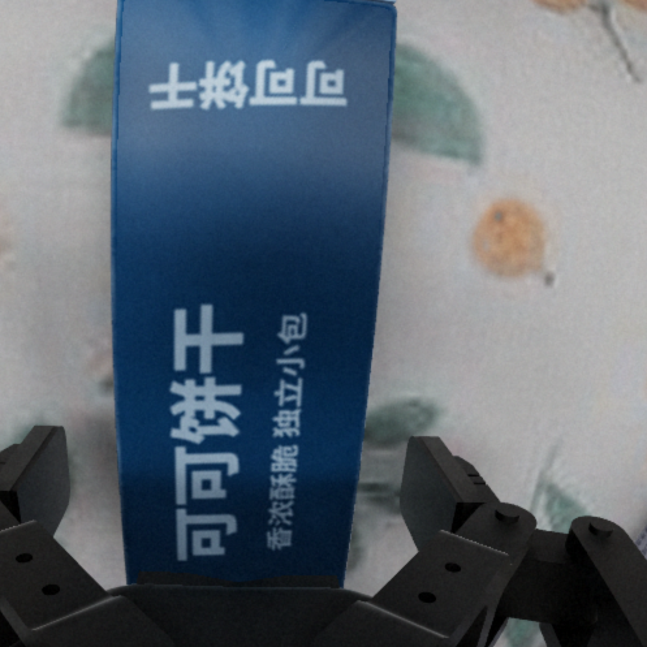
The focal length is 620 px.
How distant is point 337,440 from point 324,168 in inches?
2.09

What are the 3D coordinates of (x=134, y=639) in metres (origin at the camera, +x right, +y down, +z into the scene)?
(-0.020, 0.034, 0.059)

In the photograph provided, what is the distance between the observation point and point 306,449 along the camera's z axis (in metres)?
0.122

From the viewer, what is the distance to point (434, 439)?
0.482 ft

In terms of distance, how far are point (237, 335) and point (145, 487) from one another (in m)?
0.037

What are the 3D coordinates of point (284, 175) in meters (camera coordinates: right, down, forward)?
(-0.007, -0.027, 0.110)

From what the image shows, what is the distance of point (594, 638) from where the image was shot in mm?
88

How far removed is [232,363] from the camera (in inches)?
4.57

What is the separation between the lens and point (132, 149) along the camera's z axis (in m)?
0.105

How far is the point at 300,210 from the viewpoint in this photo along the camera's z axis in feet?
0.366

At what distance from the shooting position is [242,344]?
11.6cm

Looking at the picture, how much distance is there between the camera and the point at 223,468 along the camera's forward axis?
0.396ft

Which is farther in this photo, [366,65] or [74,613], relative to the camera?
[366,65]

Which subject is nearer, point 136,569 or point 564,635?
point 564,635

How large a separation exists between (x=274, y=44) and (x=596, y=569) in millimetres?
107

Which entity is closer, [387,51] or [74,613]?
[74,613]

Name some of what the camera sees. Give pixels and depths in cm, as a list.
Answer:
- blue snack box (240, 497): 12.3 cm

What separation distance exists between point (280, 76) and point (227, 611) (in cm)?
8.9
